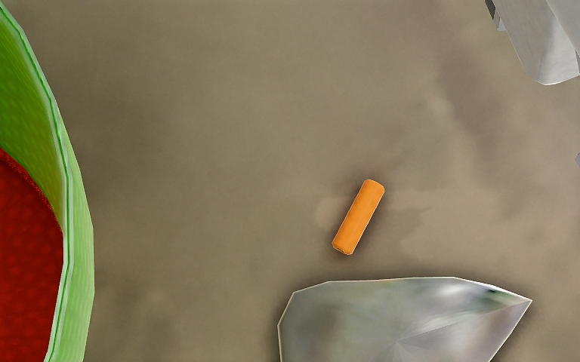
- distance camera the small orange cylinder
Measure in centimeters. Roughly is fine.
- 52 centimetres from the camera.
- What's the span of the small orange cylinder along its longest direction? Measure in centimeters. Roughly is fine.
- I'd guess 4 centimetres.
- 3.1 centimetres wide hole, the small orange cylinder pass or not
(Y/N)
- Y
